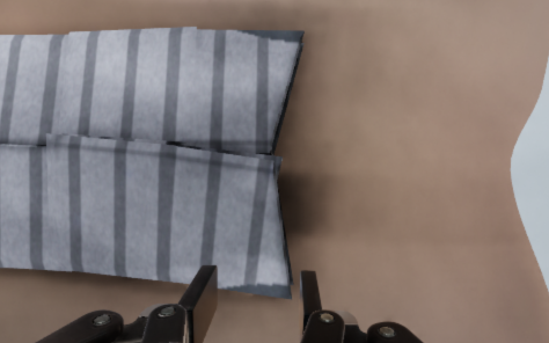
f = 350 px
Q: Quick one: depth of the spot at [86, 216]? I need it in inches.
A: 8in.
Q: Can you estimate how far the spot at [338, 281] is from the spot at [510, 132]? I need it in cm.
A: 15cm.
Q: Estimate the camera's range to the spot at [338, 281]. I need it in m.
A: 0.21m.
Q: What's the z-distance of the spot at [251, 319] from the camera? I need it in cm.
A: 21cm.
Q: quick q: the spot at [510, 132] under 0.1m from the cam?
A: No.
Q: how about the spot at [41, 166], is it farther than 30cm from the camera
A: No.
